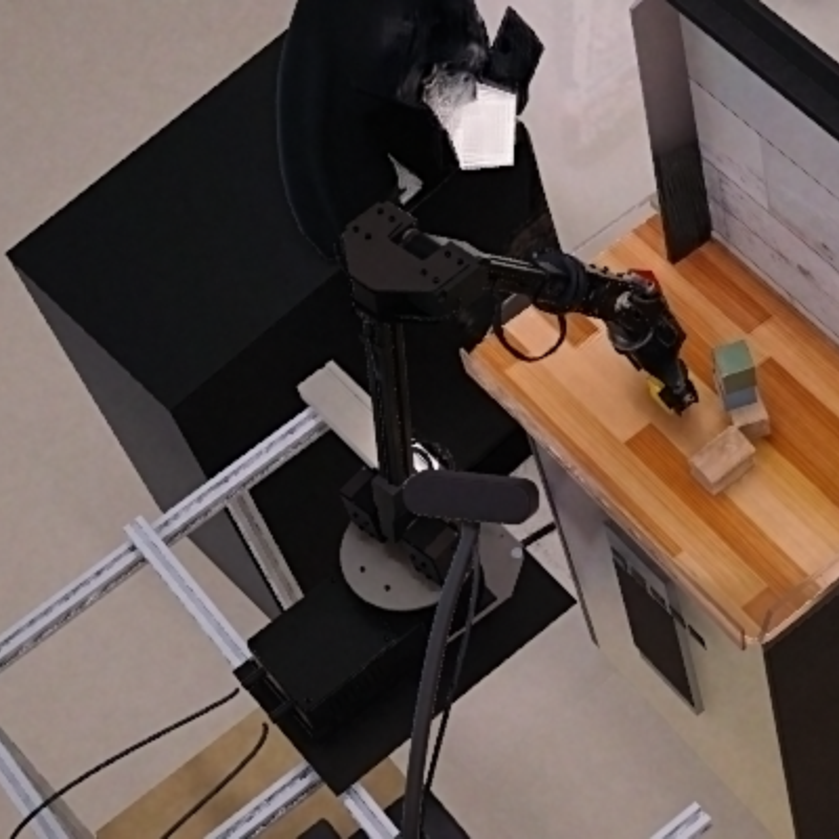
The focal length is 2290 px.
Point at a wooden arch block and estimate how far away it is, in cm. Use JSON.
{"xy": [754, 418], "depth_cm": 195.2}
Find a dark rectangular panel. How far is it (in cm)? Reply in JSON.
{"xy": [670, 636], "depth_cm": 211.7}
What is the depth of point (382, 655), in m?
1.825
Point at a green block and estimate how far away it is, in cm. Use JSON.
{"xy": [730, 366], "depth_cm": 191.4}
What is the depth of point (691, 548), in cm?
193.1
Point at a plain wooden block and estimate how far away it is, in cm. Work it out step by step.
Pixel: (714, 462)
Edge pixels: (698, 482), (748, 441)
Size in pixels = √((748 - 698)² + (482 - 441)²) = 65 px
True size ≈ 5.5 cm
Depth = focal length · true size / size in pixels = 2290 · 5.5 / 65 = 193.8 cm
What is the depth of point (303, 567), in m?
2.457
